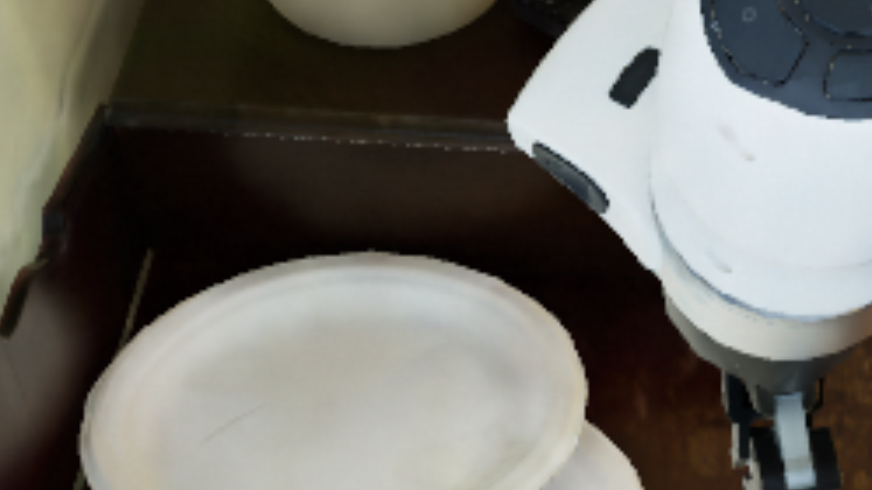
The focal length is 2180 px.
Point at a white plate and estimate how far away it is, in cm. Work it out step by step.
Pixel: (404, 379)
Endpoints: (80, 456), (584, 372)
Apparent size = √((584 − 80)² + (456 − 372)²) = 511 px
Physical size ≈ 25.8 cm
Distance = focal length × physical size ÷ apparent size = 2180 × 25.8 ÷ 511 = 110.1 cm
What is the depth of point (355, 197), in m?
1.20
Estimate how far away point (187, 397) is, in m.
1.15
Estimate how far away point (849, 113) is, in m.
0.49
